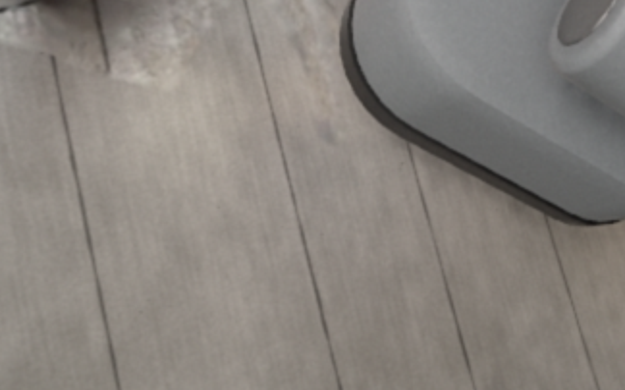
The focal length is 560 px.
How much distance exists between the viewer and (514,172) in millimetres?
746

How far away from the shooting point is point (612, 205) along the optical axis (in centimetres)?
70.3

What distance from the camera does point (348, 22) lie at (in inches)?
29.74

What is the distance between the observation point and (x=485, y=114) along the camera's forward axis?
0.637 m

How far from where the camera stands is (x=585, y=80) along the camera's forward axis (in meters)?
0.507

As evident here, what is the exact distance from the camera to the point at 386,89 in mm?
715

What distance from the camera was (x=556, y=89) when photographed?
2.037 ft

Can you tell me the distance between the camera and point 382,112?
0.760 m

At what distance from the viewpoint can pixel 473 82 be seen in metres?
0.613
